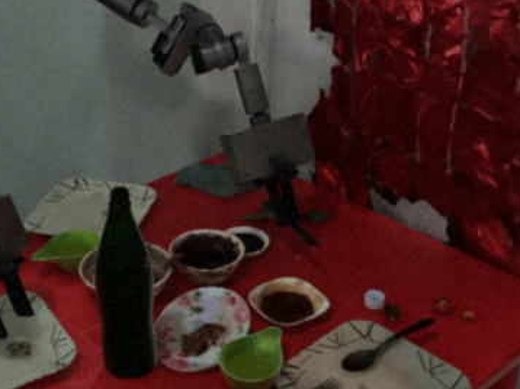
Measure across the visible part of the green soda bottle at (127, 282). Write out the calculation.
Actual size ≈ 7.9 cm
Edge pixels: (94, 284), (153, 281)
Apparent size = sqrt((153 - 94)^2 + (284 - 281)^2) = 59 px
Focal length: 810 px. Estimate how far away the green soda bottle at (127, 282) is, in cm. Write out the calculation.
Depth = focal length * actual size / apparent size = 810 * 7.9 / 59 = 108.5 cm
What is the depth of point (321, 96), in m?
1.572
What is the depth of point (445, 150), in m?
1.356
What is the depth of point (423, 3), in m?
1.293
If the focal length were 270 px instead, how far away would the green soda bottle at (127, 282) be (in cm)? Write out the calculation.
Depth = focal length * actual size / apparent size = 270 * 7.9 / 59 = 36.2 cm
